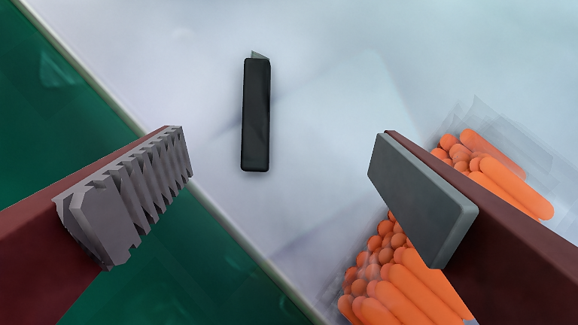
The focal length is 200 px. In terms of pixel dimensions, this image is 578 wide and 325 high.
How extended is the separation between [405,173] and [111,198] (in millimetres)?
70

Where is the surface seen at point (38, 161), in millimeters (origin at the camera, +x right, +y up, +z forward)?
(-214, 1, 172)

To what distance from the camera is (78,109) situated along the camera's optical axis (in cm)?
18.0

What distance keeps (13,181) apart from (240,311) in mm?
217

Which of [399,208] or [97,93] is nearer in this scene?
[399,208]

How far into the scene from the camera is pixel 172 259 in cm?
16.3

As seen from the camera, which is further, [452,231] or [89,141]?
[89,141]

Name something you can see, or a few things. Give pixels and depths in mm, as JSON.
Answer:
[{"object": "black utility knife", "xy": [257, 143], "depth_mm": 167}]

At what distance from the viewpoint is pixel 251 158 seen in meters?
0.17

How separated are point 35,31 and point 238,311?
316mm

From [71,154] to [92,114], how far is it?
39 mm

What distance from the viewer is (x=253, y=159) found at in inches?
6.52

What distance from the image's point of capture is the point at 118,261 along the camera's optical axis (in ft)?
0.14

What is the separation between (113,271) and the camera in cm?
16.0

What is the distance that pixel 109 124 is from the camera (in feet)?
0.59

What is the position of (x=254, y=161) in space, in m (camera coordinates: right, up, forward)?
(-0.028, 0.001, 0.165)

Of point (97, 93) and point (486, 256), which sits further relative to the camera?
point (97, 93)

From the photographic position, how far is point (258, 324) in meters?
0.16
